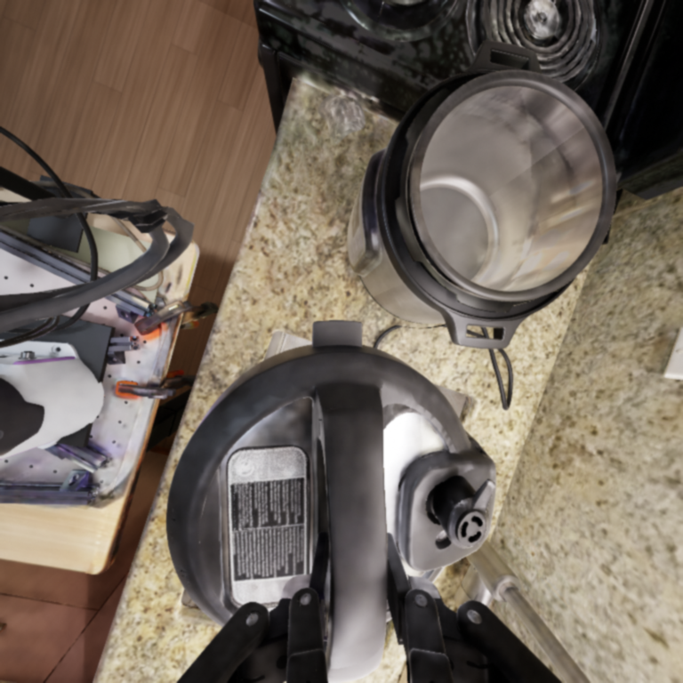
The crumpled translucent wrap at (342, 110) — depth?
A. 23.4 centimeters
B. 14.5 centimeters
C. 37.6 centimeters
C
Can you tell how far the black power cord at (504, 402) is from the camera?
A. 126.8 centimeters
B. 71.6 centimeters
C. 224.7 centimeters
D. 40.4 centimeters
D
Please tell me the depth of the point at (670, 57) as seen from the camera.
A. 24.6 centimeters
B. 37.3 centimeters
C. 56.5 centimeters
B
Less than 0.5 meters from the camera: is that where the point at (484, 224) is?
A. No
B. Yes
B
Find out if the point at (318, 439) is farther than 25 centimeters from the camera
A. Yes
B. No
B
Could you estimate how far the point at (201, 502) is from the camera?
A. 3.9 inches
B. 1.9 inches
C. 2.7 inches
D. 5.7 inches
D
